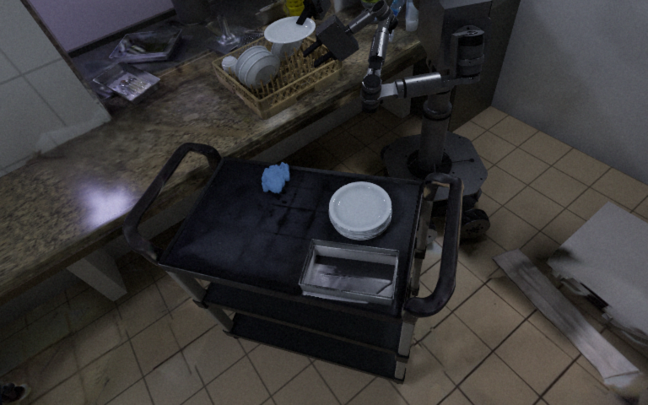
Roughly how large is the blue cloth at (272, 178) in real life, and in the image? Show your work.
Physical span ≈ 10.7 cm
Opposite edges: (261, 178), (289, 178)
Span in pixels = 289 - 261 = 28 px
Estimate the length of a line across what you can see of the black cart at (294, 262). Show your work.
Physical span ≈ 102.6 cm
Opposite edges: (126, 242), (455, 282)
Span in pixels = √((455 - 126)² + (282 - 242)²) = 331 px
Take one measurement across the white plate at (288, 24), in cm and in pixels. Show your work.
Physical span ≈ 20.2 cm
Opposite edges: (265, 36), (315, 23)
Span in pixels = √((315 - 265)² + (36 - 23)²) = 52 px
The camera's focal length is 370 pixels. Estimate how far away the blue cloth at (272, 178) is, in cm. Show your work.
Depth = focal length · physical span / span in pixels = 370 · 10.7 / 28 = 141.4 cm
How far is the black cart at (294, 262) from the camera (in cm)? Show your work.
Depth = focal length · physical span / span in pixels = 370 · 102.6 / 331 = 114.7 cm
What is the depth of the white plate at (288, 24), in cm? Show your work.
Depth = focal length · physical span / span in pixels = 370 · 20.2 / 52 = 143.7 cm
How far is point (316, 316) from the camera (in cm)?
142.7
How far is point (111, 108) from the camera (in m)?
1.946
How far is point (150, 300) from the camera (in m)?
2.168
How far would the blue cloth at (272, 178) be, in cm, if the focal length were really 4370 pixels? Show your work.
Depth = focal length · physical span / span in pixels = 4370 · 10.7 / 28 = 1670.0 cm
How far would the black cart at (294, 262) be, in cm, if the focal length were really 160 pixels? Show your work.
Depth = focal length · physical span / span in pixels = 160 · 102.6 / 331 = 49.6 cm
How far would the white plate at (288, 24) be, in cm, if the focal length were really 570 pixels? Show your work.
Depth = focal length · physical span / span in pixels = 570 · 20.2 / 52 = 221.4 cm
